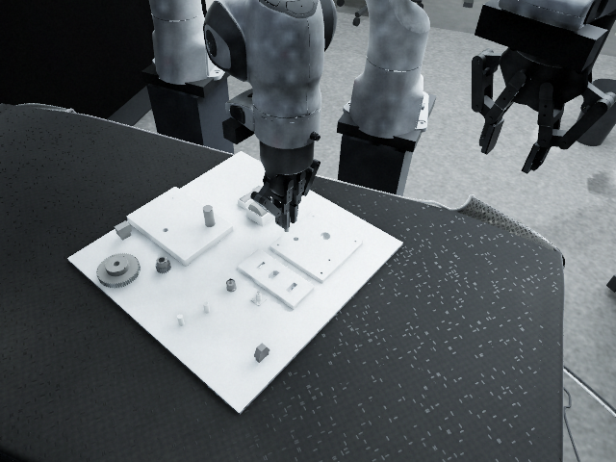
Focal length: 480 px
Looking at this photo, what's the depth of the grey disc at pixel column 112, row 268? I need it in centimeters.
71.8 cm.

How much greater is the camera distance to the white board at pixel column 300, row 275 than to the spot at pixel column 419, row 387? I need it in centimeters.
11.8 cm.

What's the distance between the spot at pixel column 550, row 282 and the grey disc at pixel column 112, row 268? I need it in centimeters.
67.9 cm.

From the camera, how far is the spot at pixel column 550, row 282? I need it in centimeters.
75.8 cm.

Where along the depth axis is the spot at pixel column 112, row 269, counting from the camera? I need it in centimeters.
71.7 cm.

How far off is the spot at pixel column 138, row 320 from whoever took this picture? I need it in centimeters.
68.0 cm.

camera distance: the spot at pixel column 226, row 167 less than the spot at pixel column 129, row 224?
No.

